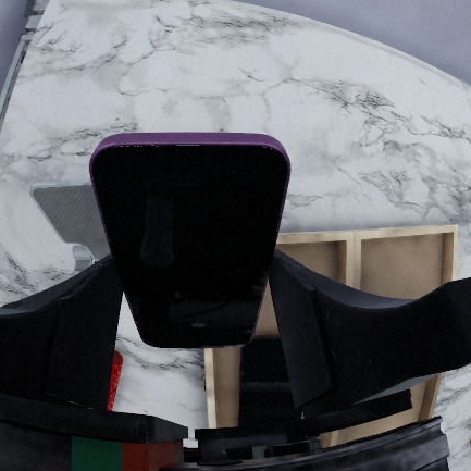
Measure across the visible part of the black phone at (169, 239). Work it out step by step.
Real size ≈ 7.0 cm
Edges: (106, 239), (277, 239)
Apparent size = 277 − 106 = 171 px
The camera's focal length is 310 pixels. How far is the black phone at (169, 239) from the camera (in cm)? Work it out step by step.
Distance = focal length × real size ÷ apparent size = 310 × 7.0 ÷ 171 = 12.7 cm
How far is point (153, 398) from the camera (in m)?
0.290
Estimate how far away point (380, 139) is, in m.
0.316
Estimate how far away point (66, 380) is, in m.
0.077
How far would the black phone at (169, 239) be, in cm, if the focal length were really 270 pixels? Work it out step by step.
Distance = focal length × real size ÷ apparent size = 270 × 7.0 ÷ 171 = 11.1 cm
